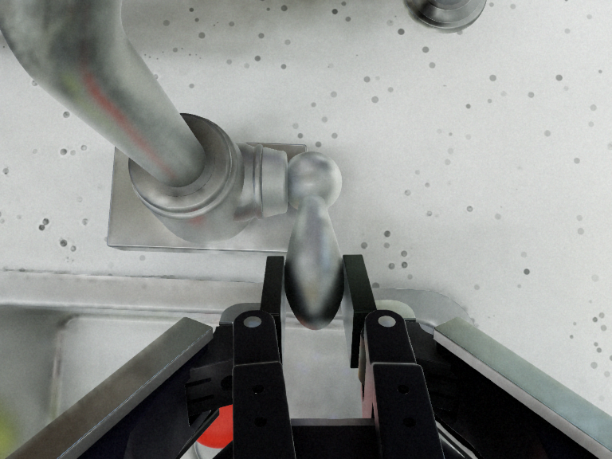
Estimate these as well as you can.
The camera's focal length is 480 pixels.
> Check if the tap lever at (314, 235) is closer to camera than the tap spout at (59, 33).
No.
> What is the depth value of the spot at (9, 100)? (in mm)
242 millimeters.
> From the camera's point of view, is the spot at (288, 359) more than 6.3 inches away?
Yes.
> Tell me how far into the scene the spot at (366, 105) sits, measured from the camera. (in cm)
Looks like 24.3 centimeters.
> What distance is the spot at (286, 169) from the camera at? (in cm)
Close to 18.7 centimeters.
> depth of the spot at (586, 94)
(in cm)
The spot at (586, 94) sits about 24.4 centimeters away.
